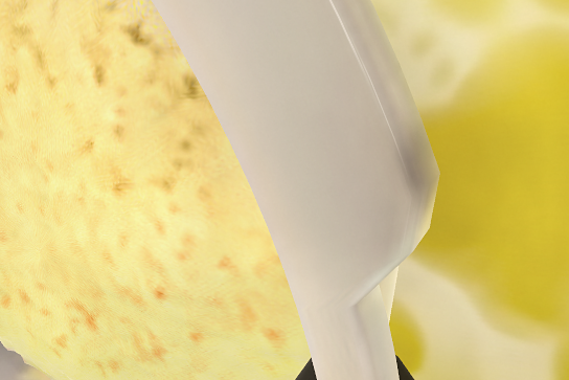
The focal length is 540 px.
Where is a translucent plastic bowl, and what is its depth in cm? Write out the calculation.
Location: (310, 162)
Edge pixels: (254, 195), (422, 121)
Size in the image = sqrt((422 - 254)**2 + (195 - 121)**2) = 184 px
Physical size ~ 2.1 cm
Distance from the camera = focal length * physical size / size in the image = 540 * 2.1 / 184 = 6.2 cm
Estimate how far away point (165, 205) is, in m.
0.145
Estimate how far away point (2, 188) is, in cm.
17.8
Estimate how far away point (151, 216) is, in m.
0.148
